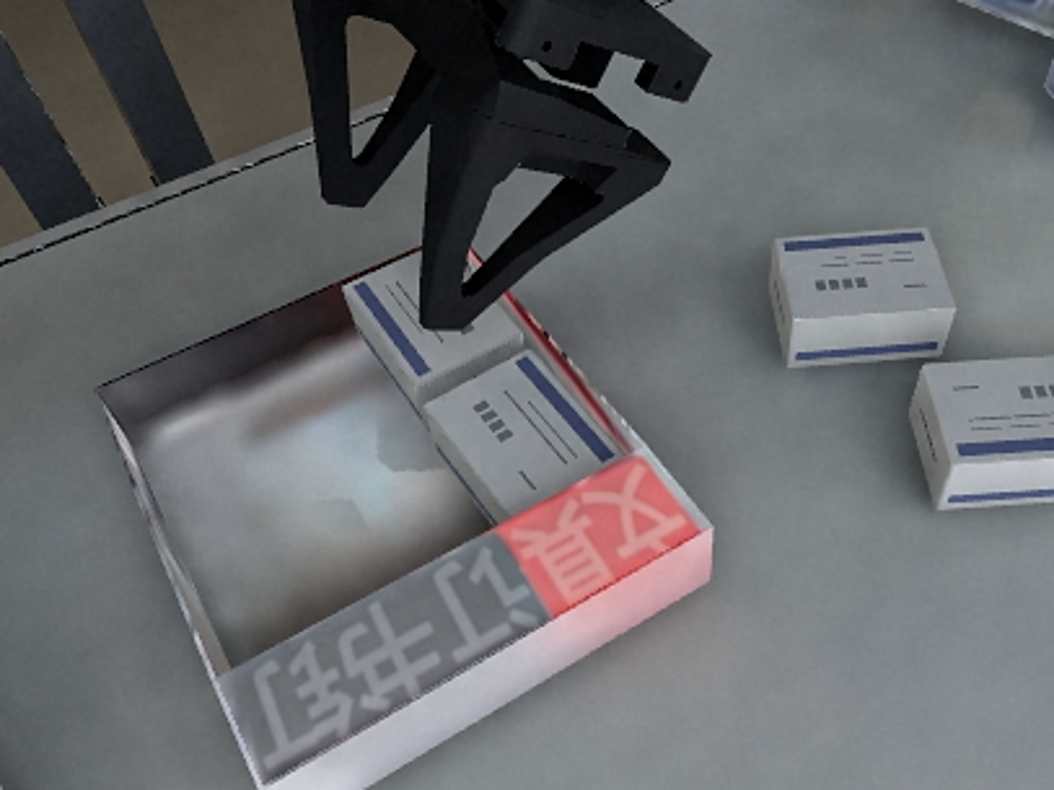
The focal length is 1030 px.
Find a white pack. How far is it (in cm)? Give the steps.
Pixel: (495, 457)
Opposite edges: (450, 470), (577, 401)
Size in the image = sqrt((577 - 450)^2 + (470 - 401)^2) = 145 px
Physical size: about 4.5 cm
Depth = focal length * physical size / size in the image = 1030 * 4.5 / 145 = 32.0 cm
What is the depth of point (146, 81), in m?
0.766
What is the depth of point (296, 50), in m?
2.043
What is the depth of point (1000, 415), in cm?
30.5
